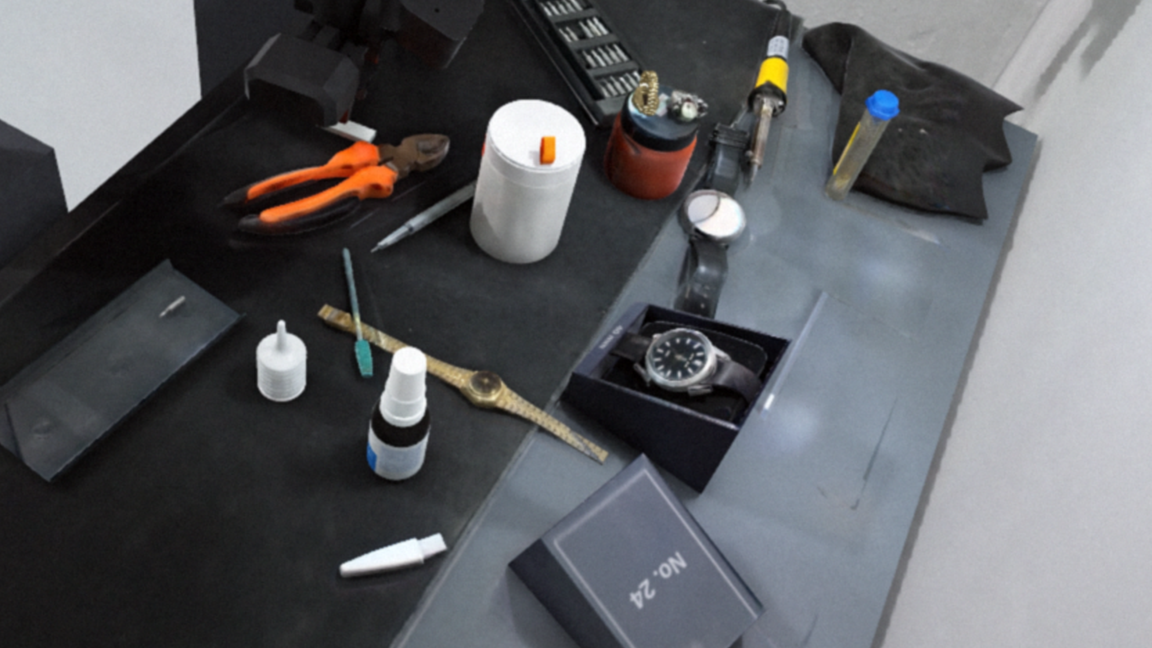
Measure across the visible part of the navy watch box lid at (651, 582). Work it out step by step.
Physical size: about 9.5 cm
Edge pixels: (577, 644), (708, 536)
Apparent size = sqrt((708 - 577)^2 + (644 - 536)^2) = 170 px
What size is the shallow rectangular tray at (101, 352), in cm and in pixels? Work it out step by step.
Physical size: about 15.2 cm
Edge pixels: (7, 449), (198, 285)
Apparent size = sqrt((198 - 7)^2 + (449 - 285)^2) = 252 px
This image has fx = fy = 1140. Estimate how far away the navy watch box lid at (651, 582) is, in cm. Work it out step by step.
Distance from the camera = focal length * physical size / apparent size = 1140 * 9.5 / 170 = 63.7 cm
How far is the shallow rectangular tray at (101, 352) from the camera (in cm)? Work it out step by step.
Distance from the camera = focal length * physical size / apparent size = 1140 * 15.2 / 252 = 68.8 cm
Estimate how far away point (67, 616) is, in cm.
59.4
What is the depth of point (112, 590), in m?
0.61
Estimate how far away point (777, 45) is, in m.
0.96
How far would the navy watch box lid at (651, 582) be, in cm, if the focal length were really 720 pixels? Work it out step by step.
Distance from the camera = focal length * physical size / apparent size = 720 * 9.5 / 170 = 40.2 cm
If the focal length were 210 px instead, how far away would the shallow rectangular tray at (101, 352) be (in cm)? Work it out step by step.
Distance from the camera = focal length * physical size / apparent size = 210 * 15.2 / 252 = 12.7 cm
